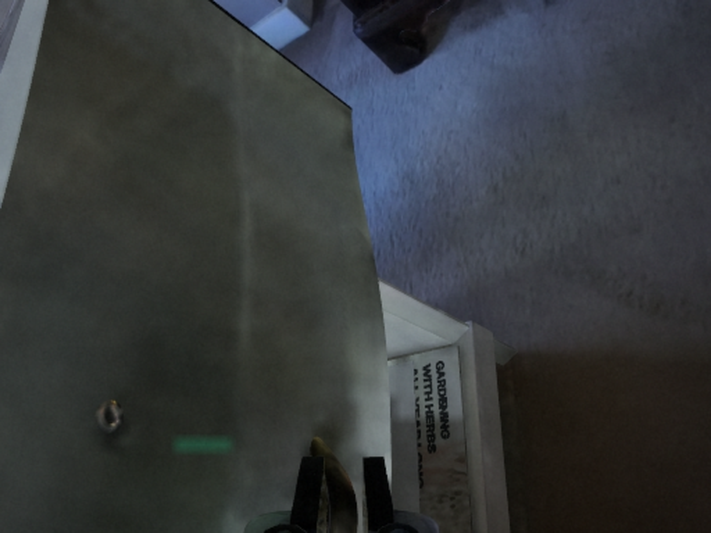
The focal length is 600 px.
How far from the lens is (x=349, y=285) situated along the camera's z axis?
0.246m

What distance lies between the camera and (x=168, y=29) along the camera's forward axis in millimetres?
229

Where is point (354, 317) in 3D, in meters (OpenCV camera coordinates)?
(0.000, 0.020, 0.240)

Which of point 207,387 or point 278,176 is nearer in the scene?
point 207,387

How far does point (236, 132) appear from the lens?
0.234m

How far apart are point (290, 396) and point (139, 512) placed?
0.205 ft

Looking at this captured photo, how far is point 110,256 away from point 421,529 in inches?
4.36

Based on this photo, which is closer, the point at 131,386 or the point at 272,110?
the point at 131,386

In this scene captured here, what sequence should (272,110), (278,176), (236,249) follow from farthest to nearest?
(272,110), (278,176), (236,249)

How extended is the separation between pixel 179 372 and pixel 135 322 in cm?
1.9

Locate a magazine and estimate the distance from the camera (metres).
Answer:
(450, 498), 0.610 metres

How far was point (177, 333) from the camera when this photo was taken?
0.173 m

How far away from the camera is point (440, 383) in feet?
2.173

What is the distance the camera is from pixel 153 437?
158 mm

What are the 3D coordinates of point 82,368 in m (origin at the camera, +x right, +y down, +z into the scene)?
(-0.068, 0.025, 0.149)

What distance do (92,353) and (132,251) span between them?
3.3 cm

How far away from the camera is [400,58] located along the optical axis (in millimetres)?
1056

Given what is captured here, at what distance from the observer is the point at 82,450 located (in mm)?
143
